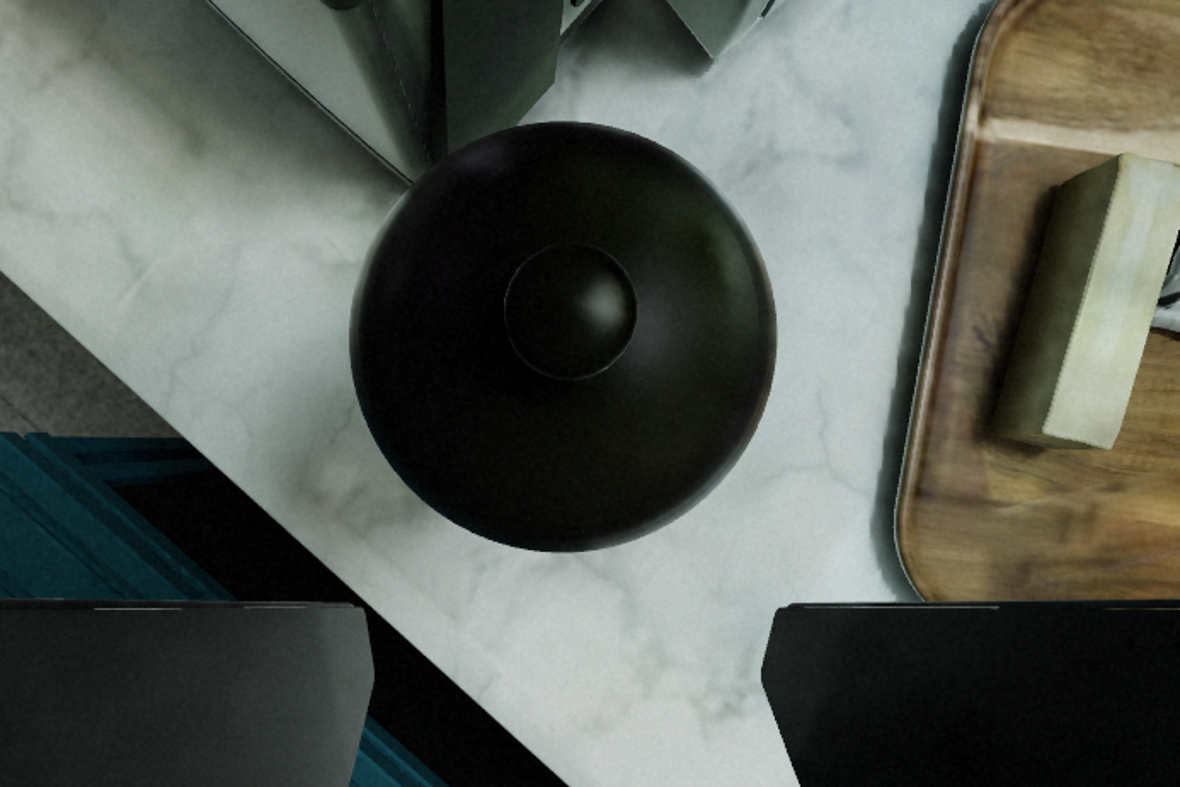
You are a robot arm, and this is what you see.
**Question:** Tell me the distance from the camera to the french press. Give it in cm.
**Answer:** Roughly 12.2 centimetres.

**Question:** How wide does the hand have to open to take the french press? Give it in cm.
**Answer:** Roughly 9.3 centimetres.

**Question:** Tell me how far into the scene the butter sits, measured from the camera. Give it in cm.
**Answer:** Roughly 28.7 centimetres.

